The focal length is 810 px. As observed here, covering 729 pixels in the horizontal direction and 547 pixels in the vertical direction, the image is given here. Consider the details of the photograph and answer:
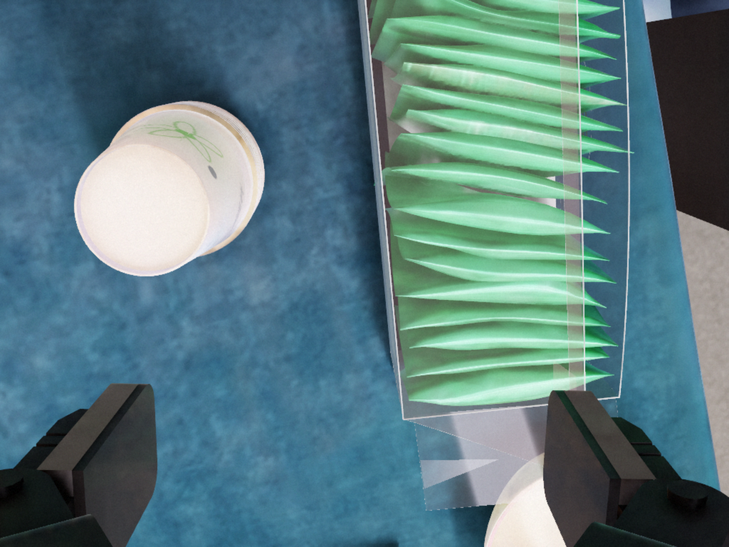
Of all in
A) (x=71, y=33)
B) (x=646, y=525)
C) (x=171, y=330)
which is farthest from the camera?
(x=171, y=330)

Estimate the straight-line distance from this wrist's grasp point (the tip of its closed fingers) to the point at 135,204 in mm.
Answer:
191

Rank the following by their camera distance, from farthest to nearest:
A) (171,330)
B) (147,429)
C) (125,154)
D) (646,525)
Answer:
(171,330) → (125,154) → (147,429) → (646,525)

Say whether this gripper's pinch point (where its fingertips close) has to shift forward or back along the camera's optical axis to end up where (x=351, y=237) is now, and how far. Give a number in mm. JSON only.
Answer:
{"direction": "forward", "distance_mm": 281}

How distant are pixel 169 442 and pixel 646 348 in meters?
0.276

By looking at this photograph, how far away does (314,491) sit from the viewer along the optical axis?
1.540 ft

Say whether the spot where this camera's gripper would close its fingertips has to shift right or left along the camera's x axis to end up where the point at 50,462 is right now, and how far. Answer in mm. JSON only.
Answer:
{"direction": "left", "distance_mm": 42}

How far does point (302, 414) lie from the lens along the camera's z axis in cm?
45.8

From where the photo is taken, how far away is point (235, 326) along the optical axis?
17.47 inches

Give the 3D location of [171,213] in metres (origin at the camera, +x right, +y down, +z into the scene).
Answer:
(-0.075, -0.023, 0.315)

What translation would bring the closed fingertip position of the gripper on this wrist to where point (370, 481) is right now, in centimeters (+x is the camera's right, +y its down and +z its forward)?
(0.6, 9.1, 31.6)

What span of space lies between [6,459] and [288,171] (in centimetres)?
23.0

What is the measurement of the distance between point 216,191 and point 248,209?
2.72 inches

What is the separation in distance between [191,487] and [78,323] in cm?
11.5

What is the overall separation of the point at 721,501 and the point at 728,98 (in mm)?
462

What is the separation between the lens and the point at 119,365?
447mm

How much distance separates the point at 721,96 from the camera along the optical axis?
1.691ft

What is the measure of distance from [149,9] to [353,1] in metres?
0.102

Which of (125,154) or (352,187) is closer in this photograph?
(125,154)

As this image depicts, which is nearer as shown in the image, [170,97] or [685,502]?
[685,502]

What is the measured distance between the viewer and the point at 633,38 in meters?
0.415

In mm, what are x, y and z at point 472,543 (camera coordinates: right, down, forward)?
(64, 161, 482)

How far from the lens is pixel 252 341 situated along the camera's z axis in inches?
17.57

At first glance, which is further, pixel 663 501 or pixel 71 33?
pixel 71 33

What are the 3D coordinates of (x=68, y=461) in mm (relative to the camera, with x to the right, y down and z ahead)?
(-42, 27, 115)

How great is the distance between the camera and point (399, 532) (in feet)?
1.568

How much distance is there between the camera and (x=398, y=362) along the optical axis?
1.162ft
